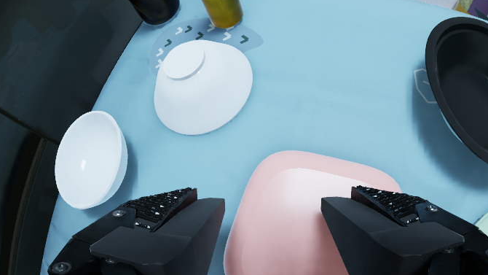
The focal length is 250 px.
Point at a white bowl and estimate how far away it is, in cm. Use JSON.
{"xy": [213, 72], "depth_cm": 21.1}
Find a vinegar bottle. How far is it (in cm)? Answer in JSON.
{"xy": [155, 6], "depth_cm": 28.1}
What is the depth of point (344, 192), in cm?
15.5
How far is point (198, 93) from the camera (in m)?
0.207
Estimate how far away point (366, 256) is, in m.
0.064
